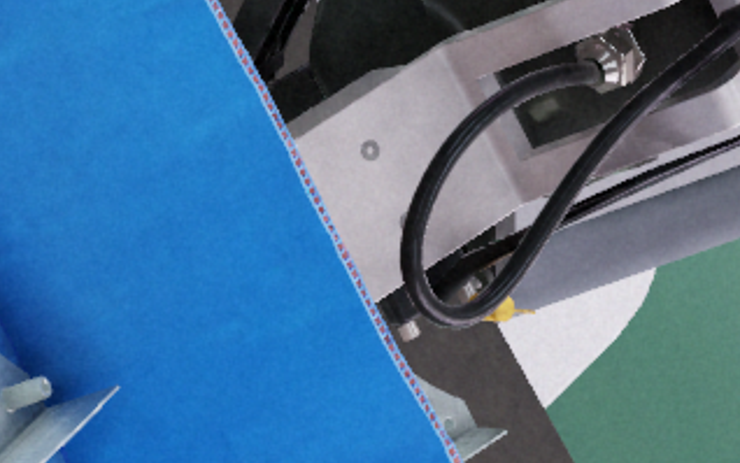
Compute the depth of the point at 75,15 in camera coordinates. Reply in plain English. About 3.8 feet from the camera.
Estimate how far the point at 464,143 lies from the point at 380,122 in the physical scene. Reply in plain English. That's roughly 0.2 feet.
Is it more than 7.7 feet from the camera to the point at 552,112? No.
